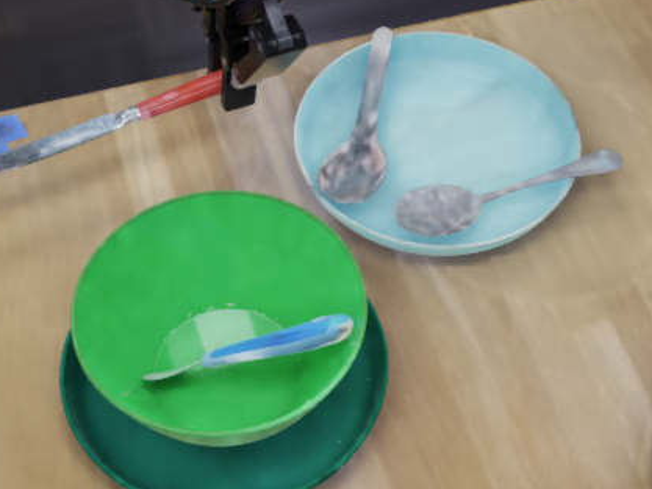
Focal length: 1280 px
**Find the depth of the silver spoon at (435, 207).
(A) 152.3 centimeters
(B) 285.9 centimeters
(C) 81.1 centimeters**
(C) 81.1 centimeters

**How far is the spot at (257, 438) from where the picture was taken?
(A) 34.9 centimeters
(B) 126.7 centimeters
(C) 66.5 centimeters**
(C) 66.5 centimeters

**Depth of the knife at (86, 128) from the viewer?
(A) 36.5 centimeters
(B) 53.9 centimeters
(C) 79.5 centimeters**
(C) 79.5 centimeters

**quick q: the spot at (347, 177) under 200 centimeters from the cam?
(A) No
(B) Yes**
(B) Yes

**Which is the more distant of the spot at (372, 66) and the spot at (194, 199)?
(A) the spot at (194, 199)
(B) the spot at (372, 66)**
(B) the spot at (372, 66)

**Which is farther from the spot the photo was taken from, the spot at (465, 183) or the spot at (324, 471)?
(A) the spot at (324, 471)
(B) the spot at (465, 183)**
(B) the spot at (465, 183)

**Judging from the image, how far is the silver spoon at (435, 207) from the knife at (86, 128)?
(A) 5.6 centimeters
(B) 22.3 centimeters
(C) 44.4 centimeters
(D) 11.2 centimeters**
(B) 22.3 centimeters

